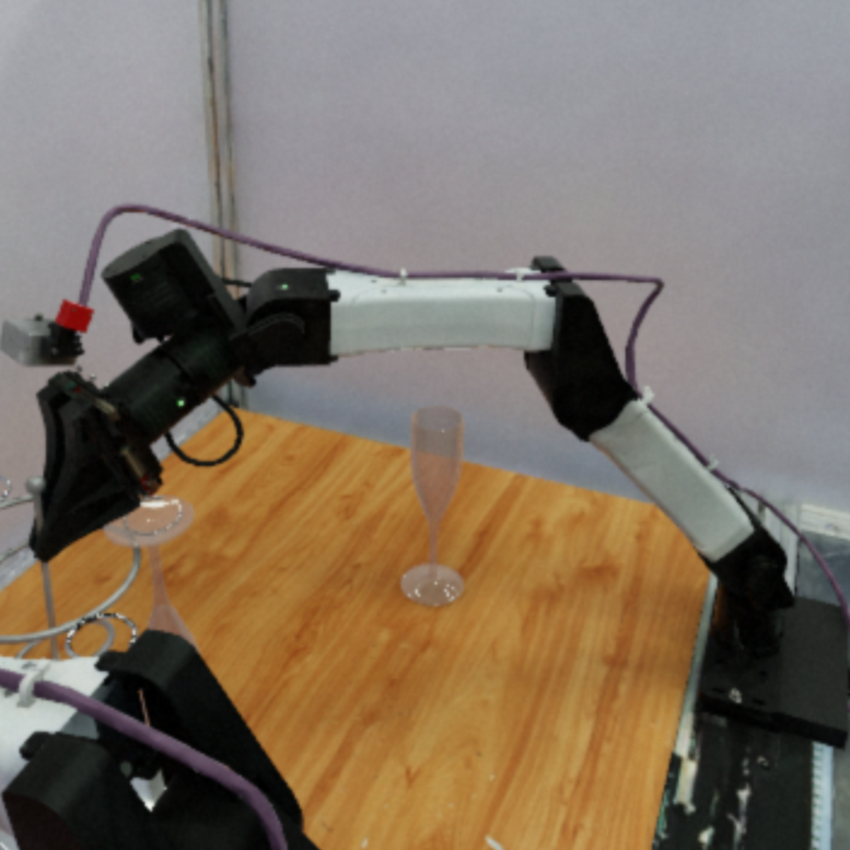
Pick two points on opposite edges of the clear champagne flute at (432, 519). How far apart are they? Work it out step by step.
Real span ~ 21.9 cm
Opposite edges: (432, 406), (432, 605)
Apparent span = 605 - 406 = 199 px
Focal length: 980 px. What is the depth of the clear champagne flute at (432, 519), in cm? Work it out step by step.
Distance from the camera = focal length * real span / apparent span = 980 * 21.9 / 199 = 107.8 cm
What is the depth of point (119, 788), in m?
0.365
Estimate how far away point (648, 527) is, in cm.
119.4
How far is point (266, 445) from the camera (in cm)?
135.9
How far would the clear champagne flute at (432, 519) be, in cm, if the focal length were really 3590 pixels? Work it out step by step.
Distance from the camera = focal length * real span / apparent span = 3590 * 21.9 / 199 = 395.1 cm
